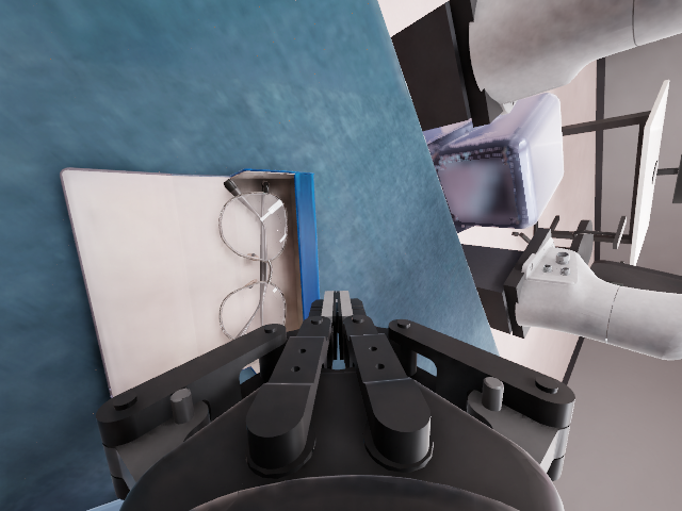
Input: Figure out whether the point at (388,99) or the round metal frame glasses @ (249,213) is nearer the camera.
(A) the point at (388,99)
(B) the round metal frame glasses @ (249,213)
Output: (B) the round metal frame glasses @ (249,213)
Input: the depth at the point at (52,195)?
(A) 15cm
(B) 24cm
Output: (A) 15cm
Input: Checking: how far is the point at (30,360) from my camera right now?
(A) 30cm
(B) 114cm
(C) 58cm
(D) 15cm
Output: (D) 15cm
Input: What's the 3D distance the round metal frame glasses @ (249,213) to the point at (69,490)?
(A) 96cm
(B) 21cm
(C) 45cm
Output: (B) 21cm
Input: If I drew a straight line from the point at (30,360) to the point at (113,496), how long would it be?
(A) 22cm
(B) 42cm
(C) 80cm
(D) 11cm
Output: (D) 11cm
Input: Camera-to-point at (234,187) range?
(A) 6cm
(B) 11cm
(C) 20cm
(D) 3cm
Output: (C) 20cm
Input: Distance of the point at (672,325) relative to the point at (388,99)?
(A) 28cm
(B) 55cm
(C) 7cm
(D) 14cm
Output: (B) 55cm
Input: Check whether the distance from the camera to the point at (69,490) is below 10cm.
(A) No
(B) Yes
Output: (A) No
